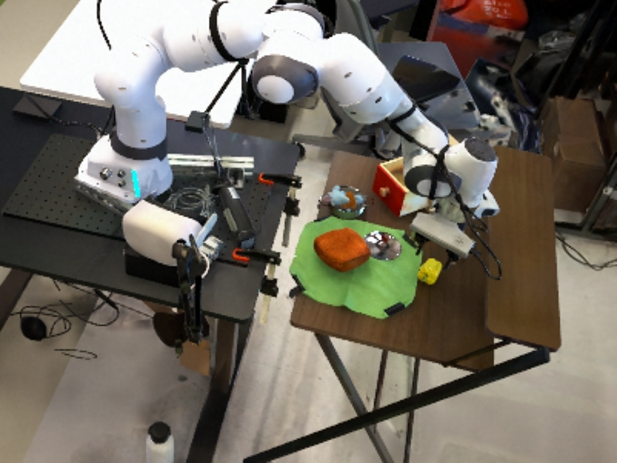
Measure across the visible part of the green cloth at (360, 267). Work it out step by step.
Physical size: about 29.6 cm
Edge pixels: (295, 251), (416, 281)
Size in pixels = sqrt((416 - 295)^2 + (281 - 251)^2) = 125 px
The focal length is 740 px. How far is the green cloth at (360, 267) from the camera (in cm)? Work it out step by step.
Depth = focal length * physical size / size in pixels = 740 * 29.6 / 125 = 175.2 cm
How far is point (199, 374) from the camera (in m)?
2.372
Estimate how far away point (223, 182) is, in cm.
178.1
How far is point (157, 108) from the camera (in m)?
1.580
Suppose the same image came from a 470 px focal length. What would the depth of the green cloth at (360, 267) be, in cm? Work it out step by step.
Depth = focal length * physical size / size in pixels = 470 * 29.6 / 125 = 111.3 cm
